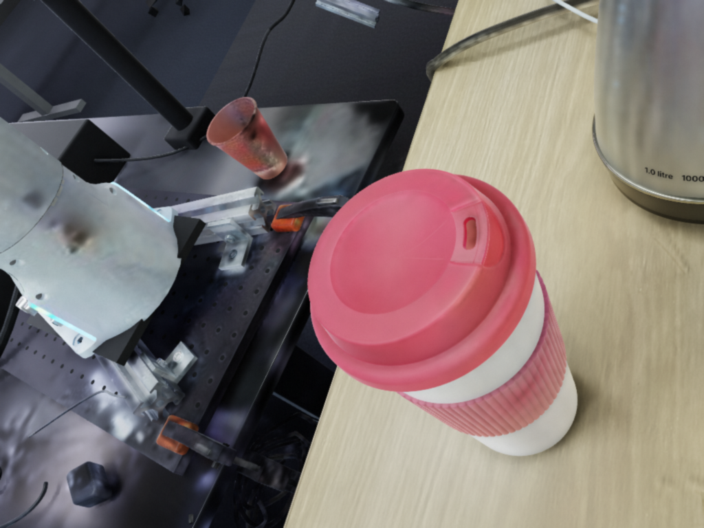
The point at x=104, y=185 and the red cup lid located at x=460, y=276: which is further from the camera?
point at x=104, y=185
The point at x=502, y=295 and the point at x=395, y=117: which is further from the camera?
point at x=395, y=117
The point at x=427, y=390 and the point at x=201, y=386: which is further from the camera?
point at x=201, y=386
